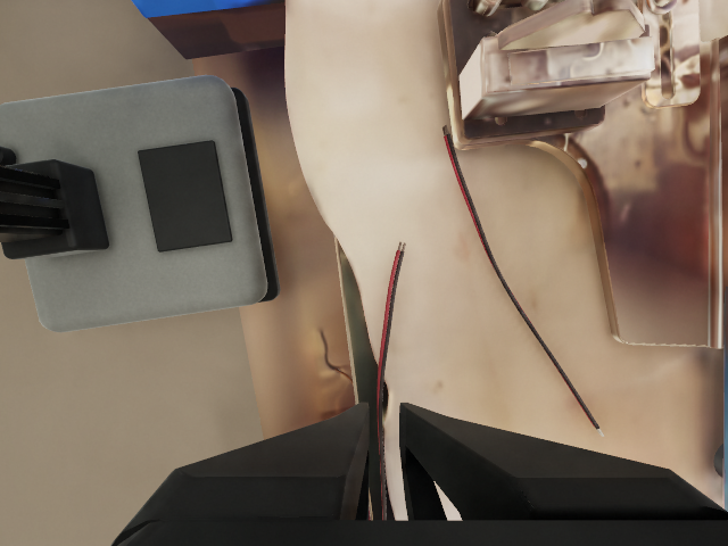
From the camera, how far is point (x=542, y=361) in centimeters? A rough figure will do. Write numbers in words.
Thirteen centimetres

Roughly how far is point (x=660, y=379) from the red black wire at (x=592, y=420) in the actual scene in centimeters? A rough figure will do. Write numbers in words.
Three centimetres

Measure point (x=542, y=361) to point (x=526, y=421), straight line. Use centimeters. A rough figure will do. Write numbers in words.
Three centimetres

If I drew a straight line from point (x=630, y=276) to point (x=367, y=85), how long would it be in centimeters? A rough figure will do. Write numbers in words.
Thirteen centimetres

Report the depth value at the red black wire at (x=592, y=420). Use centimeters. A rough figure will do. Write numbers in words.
Thirteen centimetres

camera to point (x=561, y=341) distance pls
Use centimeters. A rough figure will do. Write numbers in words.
Thirteen centimetres

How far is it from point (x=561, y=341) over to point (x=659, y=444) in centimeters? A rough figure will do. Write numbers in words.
Six centimetres

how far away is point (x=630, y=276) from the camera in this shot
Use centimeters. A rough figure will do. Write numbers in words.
Thirteen centimetres

